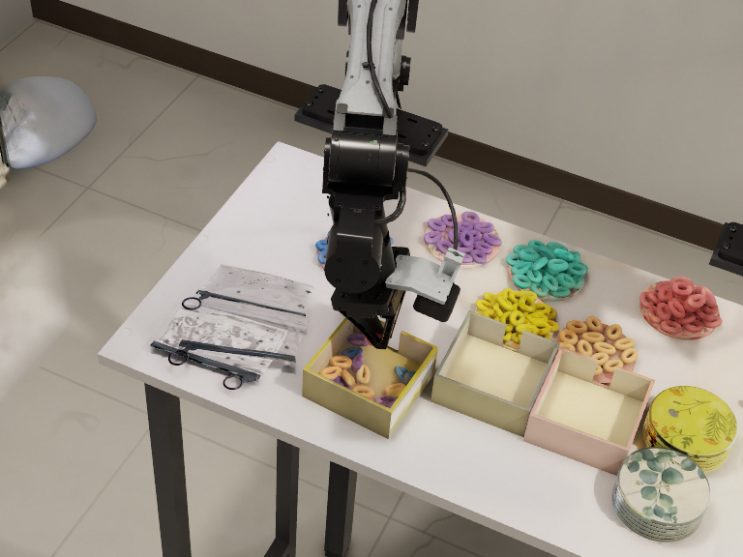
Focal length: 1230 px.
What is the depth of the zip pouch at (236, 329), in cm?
149.1
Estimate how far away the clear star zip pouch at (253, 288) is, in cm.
152.1
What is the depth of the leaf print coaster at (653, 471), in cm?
128.1
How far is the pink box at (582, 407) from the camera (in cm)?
137.3
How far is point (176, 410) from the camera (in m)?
1.579
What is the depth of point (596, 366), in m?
1.456
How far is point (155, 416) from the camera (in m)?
1.569
